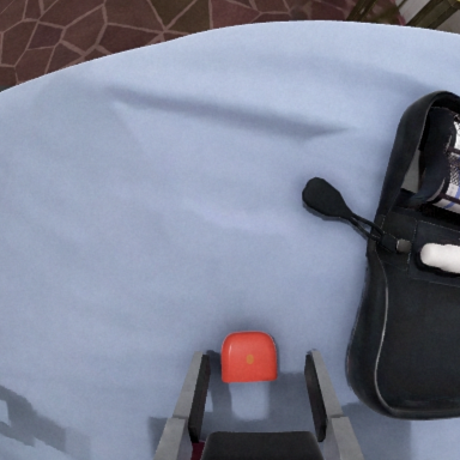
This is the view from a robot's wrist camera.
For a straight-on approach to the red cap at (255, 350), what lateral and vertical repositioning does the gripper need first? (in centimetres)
left: 0.1cm, up: 0.5cm

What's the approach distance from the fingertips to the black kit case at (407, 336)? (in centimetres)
1.8cm

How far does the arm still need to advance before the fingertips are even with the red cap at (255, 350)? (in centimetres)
0.5cm

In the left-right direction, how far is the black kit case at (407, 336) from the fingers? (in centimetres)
right: 8.8cm

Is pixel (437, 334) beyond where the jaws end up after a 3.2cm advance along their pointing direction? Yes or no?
no

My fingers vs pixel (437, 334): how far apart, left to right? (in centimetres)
right: 11.2cm

